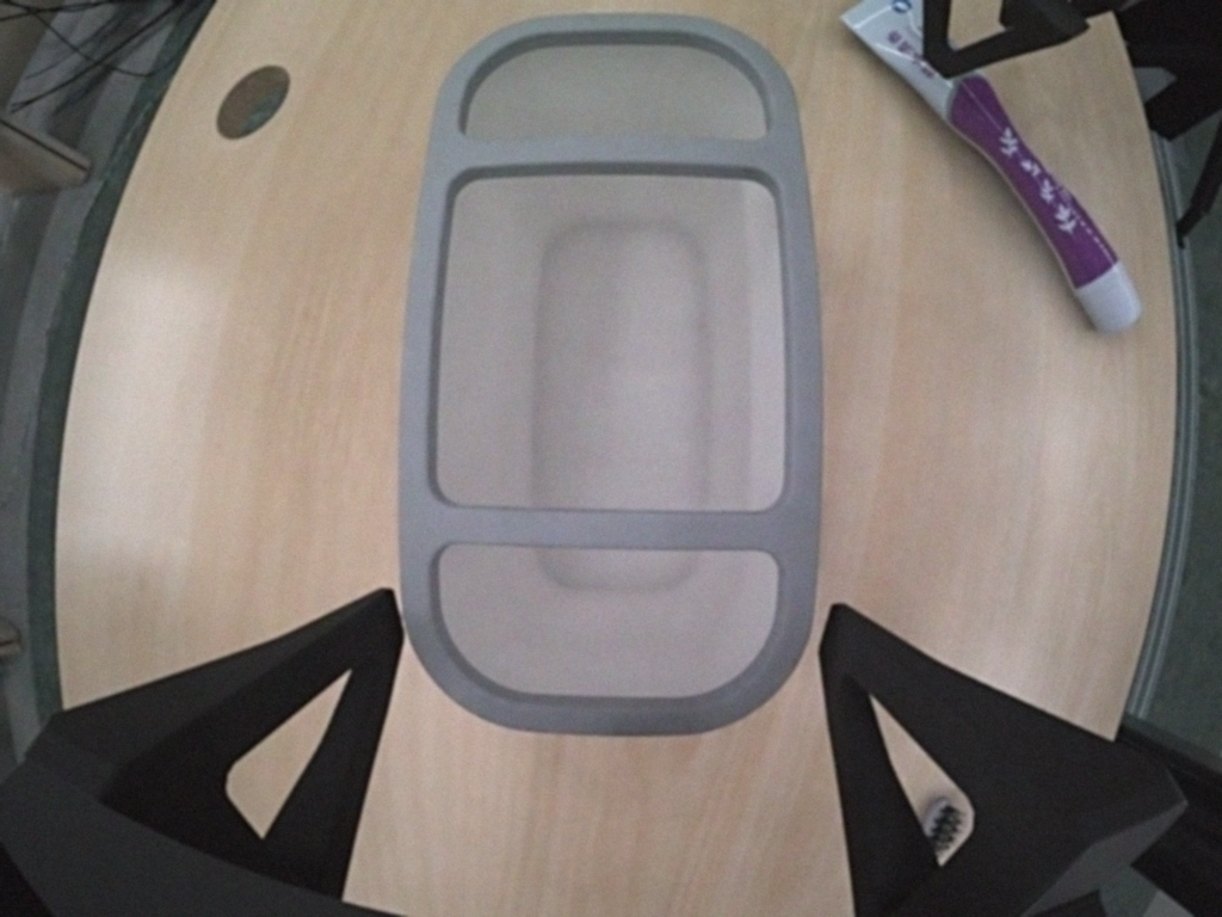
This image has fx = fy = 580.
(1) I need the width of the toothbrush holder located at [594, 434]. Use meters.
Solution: Best guess: 0.078 m.
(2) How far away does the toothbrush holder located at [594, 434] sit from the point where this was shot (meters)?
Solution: Around 0.213 m.
